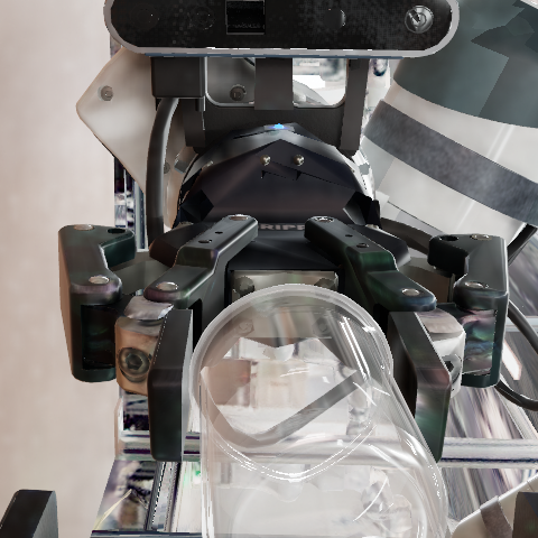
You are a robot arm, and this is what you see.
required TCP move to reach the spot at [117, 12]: 52mm left, 95mm up, 150mm forward
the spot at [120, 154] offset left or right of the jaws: 60mm left
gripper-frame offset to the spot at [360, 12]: 30mm right, 95mm up, 150mm forward
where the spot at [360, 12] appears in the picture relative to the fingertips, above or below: above
